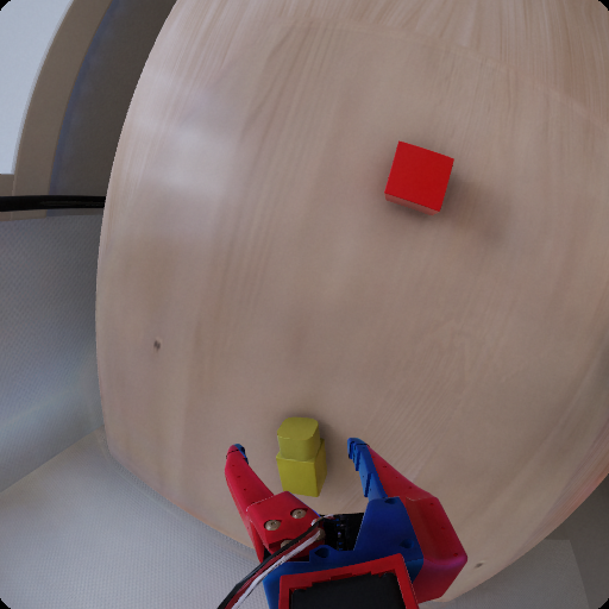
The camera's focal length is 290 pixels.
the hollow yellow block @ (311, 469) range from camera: 19.1 centimeters
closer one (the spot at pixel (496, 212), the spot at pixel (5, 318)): the spot at pixel (496, 212)
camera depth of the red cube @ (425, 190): 13.1 centimeters
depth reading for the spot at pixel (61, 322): 34.8 centimeters
